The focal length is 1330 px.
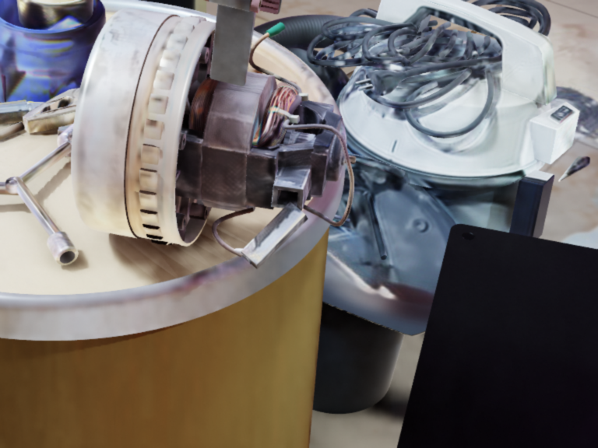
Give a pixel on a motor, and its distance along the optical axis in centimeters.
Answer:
[153, 187], 79.2 centimeters

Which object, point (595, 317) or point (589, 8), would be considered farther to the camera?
point (589, 8)

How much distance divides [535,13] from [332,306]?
18.31 inches

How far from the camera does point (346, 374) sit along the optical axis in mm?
1525

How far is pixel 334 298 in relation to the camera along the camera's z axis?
4.749ft

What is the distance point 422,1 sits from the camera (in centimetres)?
156.6

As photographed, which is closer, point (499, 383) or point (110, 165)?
point (110, 165)

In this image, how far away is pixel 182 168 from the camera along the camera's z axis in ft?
2.67

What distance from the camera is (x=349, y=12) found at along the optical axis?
2377mm

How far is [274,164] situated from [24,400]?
0.769 ft

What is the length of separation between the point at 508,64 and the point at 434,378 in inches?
19.99

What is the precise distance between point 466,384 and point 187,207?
403 millimetres

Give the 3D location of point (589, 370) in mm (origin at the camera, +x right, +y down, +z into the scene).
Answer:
(258, 130, 1182)

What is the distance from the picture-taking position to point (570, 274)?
1290 millimetres

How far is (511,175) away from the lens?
1.53 metres

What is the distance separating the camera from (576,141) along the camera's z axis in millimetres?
2081

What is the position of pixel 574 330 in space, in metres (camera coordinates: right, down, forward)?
(0.253, 0.098, 1.224)

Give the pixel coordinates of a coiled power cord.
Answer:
(374,82)

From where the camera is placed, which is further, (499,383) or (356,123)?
(356,123)
